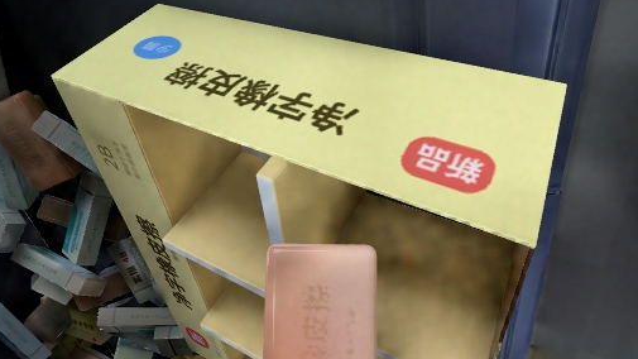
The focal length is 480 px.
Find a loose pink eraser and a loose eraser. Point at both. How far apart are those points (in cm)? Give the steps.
Loose pink eraser: pixel (311, 343), depth ≈ 10.3 cm
Loose eraser: pixel (94, 196), depth ≈ 28.0 cm
Difference across the image ≈ 14.3 cm
Depth difference = 28.0 - 10.3 = 17.7 cm
Straight-line distance = √(difference across the image² + depth difference²) = √(14.3² + 17.7²) = 22.8 cm
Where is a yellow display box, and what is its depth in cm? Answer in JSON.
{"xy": [158, 130], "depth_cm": 16.2}
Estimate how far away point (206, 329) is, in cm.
21.7
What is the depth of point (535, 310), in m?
0.759
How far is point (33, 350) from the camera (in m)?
0.334
